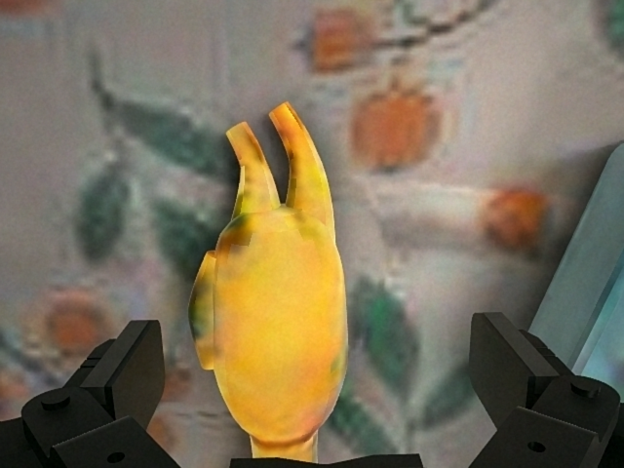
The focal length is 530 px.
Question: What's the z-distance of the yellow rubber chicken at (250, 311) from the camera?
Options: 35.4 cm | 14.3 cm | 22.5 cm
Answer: 14.3 cm

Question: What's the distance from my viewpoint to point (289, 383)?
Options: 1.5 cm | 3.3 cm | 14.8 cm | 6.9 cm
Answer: 14.8 cm

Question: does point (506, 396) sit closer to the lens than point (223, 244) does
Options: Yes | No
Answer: Yes

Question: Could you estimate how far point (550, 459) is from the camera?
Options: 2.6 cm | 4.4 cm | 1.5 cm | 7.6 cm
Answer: 7.6 cm

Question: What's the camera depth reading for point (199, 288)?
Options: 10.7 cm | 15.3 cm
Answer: 15.3 cm

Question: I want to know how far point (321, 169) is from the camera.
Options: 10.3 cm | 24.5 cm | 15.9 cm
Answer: 15.9 cm

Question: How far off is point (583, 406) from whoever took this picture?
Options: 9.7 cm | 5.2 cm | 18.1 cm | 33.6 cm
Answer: 9.7 cm

